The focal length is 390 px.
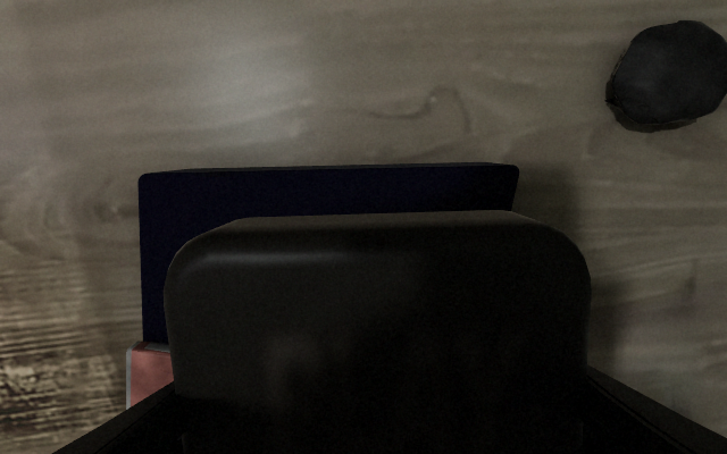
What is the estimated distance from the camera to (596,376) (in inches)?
3.23

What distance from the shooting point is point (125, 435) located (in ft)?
0.217

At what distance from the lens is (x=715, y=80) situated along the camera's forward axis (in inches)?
6.96

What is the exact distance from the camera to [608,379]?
0.263 ft

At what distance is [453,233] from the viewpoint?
2.90 inches

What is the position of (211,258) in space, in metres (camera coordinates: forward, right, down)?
(0.074, -0.029, 0.006)

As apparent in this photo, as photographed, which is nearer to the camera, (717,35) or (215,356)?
(215,356)

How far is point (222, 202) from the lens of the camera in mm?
171

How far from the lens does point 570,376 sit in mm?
77

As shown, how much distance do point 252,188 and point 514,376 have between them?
0.129 meters

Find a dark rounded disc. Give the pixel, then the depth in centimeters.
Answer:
(675,76), 17.7 centimeters

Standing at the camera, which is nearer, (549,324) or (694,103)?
(549,324)

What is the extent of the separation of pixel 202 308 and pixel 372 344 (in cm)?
3.4

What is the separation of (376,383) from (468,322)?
2.2cm

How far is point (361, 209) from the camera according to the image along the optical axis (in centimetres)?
17.1

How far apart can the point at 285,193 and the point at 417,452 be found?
0.117 meters

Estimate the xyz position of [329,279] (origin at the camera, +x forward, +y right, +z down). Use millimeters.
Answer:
(75, -6, 10)
